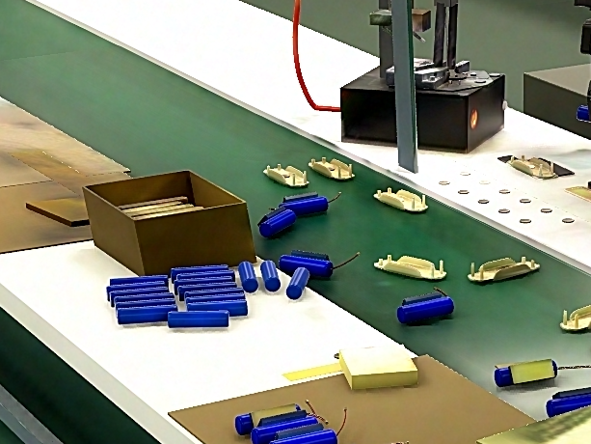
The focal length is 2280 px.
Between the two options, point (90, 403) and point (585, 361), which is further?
point (90, 403)

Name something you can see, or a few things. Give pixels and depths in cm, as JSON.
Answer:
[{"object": "grey metal post", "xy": [406, 148], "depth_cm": 315.2}]

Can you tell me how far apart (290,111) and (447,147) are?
34.4 cm

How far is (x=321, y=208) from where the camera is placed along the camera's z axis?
3001mm

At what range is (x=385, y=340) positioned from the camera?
2.500 metres

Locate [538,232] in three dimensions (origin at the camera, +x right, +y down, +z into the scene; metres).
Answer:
(0.305, 0.013, 2.869)

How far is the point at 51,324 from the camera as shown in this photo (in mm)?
2579

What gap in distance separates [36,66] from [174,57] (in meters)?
0.235

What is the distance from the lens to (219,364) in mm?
2441

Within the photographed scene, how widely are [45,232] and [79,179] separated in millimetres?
248

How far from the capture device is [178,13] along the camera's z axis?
13.907ft

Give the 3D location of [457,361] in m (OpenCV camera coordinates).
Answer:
(0.175, 0.150, 2.459)

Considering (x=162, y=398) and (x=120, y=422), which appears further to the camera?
(x=120, y=422)

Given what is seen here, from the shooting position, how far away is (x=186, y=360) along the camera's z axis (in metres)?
2.455

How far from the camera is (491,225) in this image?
2.933 m

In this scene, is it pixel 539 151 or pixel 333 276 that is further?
pixel 539 151

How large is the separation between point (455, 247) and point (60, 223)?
513mm

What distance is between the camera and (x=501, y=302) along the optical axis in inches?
104.03
